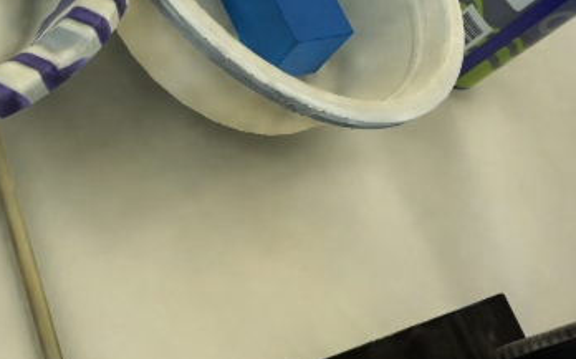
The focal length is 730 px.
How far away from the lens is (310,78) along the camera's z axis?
30.9cm

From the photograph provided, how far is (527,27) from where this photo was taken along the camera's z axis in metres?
0.346

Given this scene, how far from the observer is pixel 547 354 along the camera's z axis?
13.1cm

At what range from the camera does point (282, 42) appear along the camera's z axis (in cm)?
27.8

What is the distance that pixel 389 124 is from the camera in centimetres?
24.2

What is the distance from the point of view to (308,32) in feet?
0.905

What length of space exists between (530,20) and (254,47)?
0.133m

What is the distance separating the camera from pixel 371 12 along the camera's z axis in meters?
0.316

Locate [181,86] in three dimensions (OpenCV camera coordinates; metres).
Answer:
(-0.036, -0.031, 0.244)

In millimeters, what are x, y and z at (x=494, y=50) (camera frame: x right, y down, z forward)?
(96, -61, 358)

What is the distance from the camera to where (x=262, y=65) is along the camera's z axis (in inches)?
8.32
